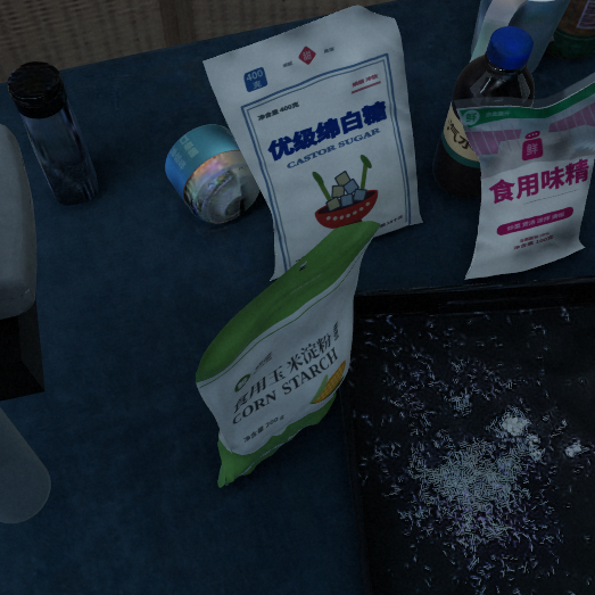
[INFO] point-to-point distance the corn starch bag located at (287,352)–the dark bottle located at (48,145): 27cm
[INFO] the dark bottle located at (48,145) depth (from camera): 57cm
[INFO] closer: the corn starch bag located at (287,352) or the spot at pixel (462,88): the corn starch bag located at (287,352)
